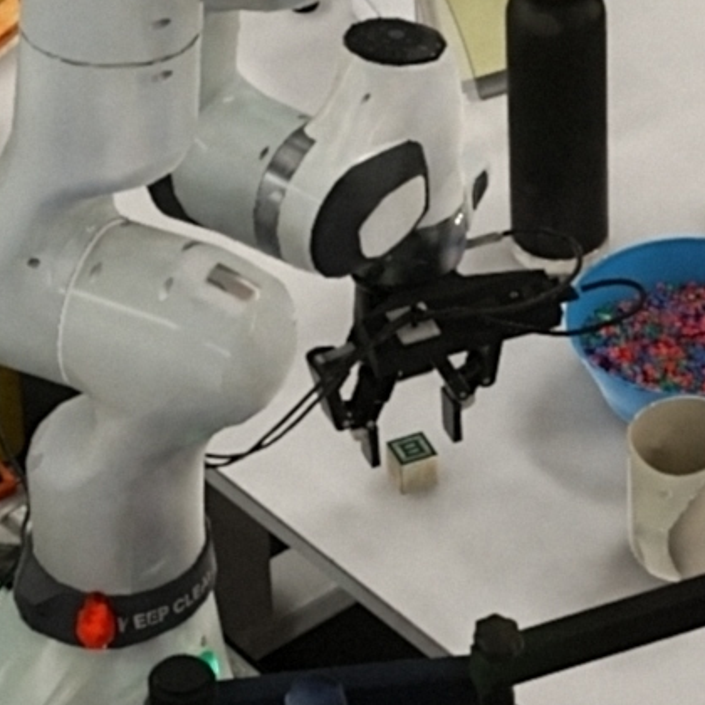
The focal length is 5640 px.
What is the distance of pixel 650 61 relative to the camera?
14.138ft

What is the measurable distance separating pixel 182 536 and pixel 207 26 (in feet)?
1.096

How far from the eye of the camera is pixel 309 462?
12.997 ft

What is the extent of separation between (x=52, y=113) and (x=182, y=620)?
393mm

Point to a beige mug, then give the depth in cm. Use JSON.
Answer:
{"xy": [678, 442], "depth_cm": 386.7}

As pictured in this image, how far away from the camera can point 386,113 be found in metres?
3.671

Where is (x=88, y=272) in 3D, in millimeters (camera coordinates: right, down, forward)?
(-161, -49, 3433)

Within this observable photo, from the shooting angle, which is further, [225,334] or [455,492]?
[455,492]

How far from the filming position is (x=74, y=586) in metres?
3.571

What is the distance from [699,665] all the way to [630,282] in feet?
0.857

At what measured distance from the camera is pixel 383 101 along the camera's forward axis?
12.043ft

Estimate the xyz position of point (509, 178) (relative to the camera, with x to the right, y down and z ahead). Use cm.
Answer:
(11.4, -12.6, 409.3)

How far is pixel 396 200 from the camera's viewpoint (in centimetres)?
367.0

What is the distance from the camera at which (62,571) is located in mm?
3568

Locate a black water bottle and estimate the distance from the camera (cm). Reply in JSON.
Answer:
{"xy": [574, 67], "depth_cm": 399.4}

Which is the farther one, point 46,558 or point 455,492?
point 455,492

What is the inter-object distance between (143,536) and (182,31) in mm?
359

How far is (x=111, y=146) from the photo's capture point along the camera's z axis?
3367 millimetres
